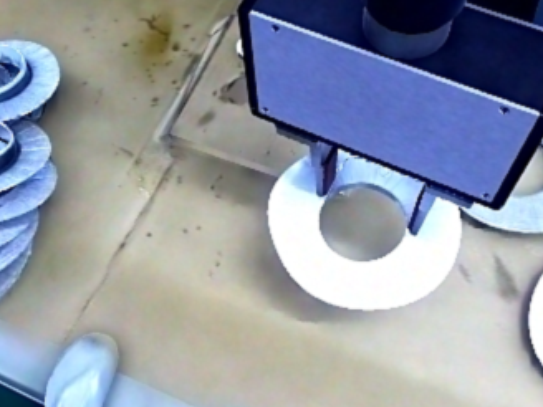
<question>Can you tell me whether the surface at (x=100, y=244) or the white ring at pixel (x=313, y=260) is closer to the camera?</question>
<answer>the white ring at pixel (x=313, y=260)</answer>
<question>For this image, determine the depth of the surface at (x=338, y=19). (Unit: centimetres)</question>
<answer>29.9 centimetres</answer>
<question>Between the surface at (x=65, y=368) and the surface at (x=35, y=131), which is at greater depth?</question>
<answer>the surface at (x=35, y=131)</answer>
